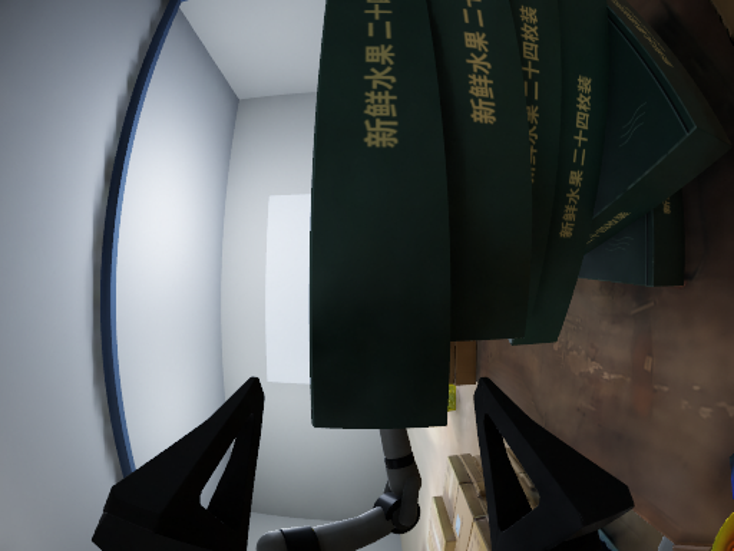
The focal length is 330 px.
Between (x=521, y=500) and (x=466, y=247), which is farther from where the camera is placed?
(x=466, y=247)

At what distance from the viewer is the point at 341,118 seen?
0.507ft

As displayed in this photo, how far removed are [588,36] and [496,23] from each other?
0.132m

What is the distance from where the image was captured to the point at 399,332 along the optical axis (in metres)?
0.148

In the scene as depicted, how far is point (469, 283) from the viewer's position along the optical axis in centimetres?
19.3

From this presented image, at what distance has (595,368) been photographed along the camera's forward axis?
42.4cm

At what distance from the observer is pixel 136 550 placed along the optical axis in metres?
0.042

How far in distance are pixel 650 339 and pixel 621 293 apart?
0.087 meters

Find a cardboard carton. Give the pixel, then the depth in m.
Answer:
(445, 543), 1.397 m

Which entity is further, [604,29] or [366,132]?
[604,29]

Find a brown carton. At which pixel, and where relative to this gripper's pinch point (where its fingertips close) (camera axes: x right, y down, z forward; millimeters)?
[468,366], offset (337, 259, 907)

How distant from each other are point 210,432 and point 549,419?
26.25 inches

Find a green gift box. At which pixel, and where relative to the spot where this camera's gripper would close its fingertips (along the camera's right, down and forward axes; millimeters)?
(361, 78), offset (-4, -153, 29)

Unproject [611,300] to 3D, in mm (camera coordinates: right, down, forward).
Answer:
(367, 38, 397)

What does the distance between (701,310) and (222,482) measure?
441mm

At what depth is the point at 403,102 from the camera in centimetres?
15.5

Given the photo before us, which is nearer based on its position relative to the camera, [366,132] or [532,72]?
[366,132]

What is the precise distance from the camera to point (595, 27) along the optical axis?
19.4 centimetres

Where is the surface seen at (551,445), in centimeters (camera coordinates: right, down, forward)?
(5.4, 5.0, 7.6)

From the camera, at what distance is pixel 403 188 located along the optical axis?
0.499 feet
